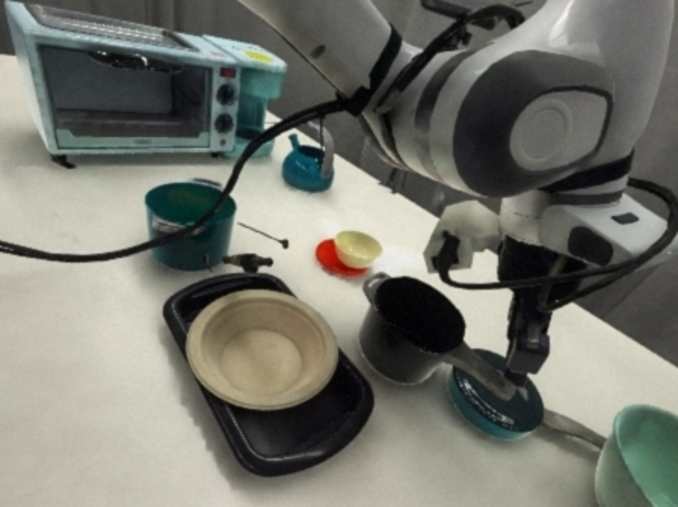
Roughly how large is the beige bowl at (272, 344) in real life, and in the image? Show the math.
True size ≈ 15.5 cm
Edge pixels: (186, 350), (337, 350)
Apparent size = 337 − 186 = 151 px
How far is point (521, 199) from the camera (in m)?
0.29
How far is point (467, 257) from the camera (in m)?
0.29
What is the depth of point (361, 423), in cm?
34.2
